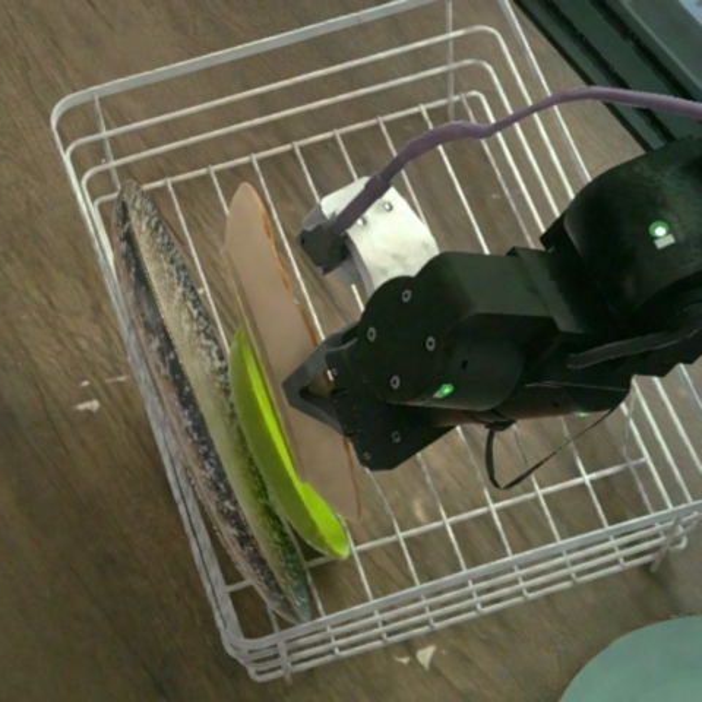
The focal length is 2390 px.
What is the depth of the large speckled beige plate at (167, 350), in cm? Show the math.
Actual size: about 24.6 cm
Edge pixels: (119, 189), (279, 615)
Size in pixels = sqrt((279 - 119)^2 + (615 - 189)^2) = 455 px
Distance = focal length * actual size / size in pixels = 2390 * 24.6 / 455 = 129.2 cm
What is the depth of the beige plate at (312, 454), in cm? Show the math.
Actual size: about 18.3 cm
Edge pixels: (234, 196), (340, 514)
Size in pixels = sqrt((340 - 234)^2 + (514 - 196)^2) = 335 px
Distance = focal length * actual size / size in pixels = 2390 * 18.3 / 335 = 130.6 cm
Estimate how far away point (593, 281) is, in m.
1.09
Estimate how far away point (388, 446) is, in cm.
115.4
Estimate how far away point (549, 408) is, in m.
1.10
